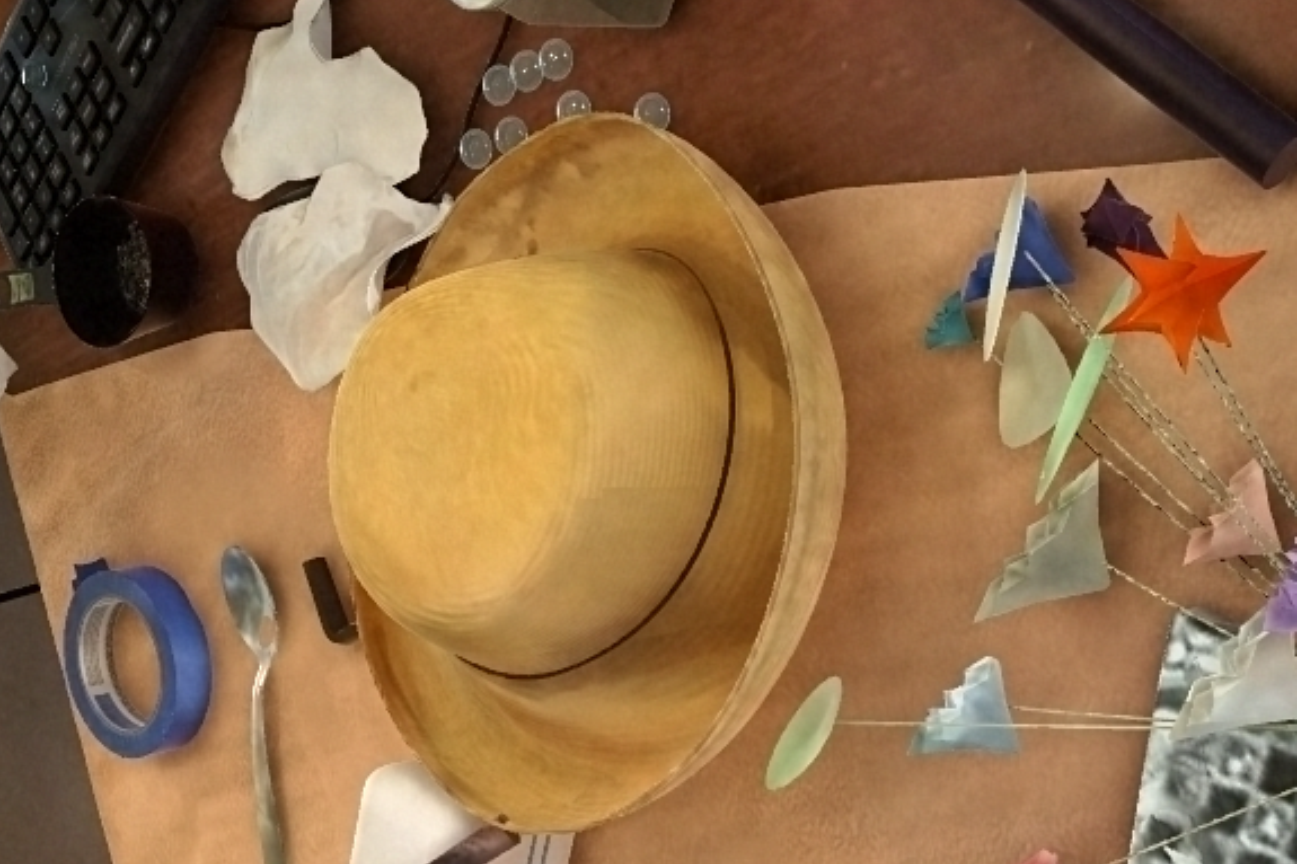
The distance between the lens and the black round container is 135.2 cm.
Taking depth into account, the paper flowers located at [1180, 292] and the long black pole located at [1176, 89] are 15.6 cm apart.
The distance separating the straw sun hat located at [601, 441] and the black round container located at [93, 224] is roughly 48.1 cm.
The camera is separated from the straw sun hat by 97.0 cm.
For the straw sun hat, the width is 22.4 cm.
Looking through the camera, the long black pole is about 86.6 cm away.
